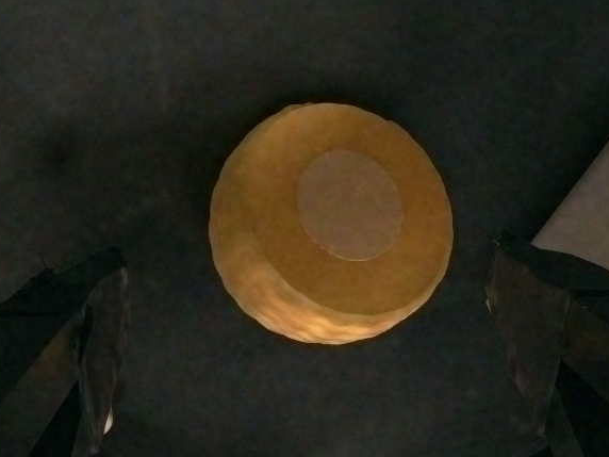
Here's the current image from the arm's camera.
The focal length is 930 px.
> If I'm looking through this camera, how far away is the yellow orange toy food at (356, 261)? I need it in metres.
Looking through the camera, the yellow orange toy food at (356, 261) is about 0.141 m away.
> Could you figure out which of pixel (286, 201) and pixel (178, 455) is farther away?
Measured from the camera, the farther of pixel (286, 201) and pixel (178, 455) is pixel (178, 455).
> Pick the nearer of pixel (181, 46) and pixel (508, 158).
Between pixel (181, 46) and pixel (508, 158), the one that comes first in depth is pixel (181, 46).
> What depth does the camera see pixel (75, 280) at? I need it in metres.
From the lens, pixel (75, 280) is about 0.125 m away.
